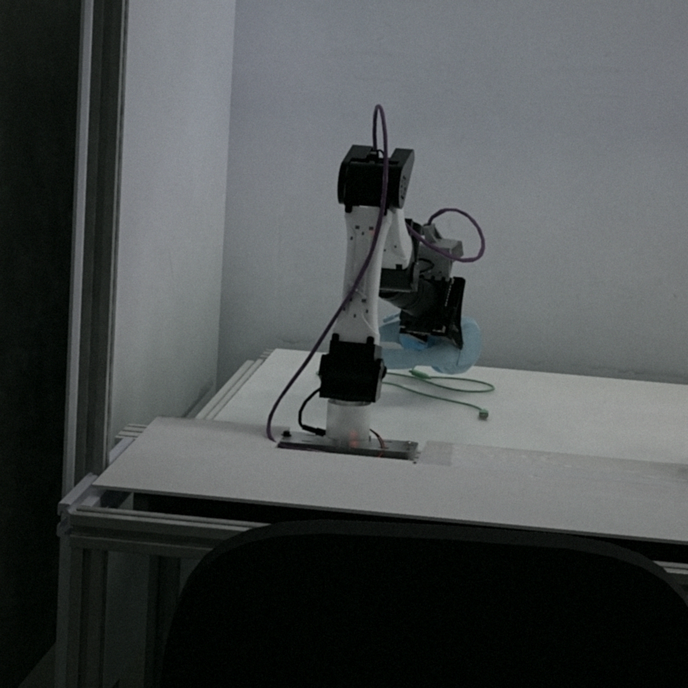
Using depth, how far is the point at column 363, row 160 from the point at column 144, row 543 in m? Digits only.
0.74
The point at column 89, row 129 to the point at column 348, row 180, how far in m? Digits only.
0.45
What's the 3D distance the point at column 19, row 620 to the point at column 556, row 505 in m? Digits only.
0.90
